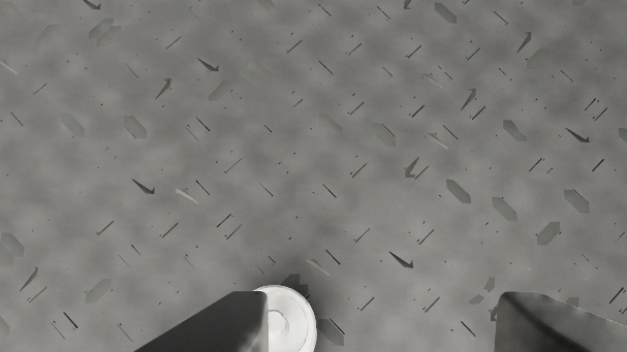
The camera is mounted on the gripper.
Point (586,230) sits 14.6 cm from the camera.
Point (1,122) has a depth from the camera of 14.5 cm.
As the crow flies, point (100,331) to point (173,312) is 1.3 cm.
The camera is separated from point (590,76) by 15.5 cm.
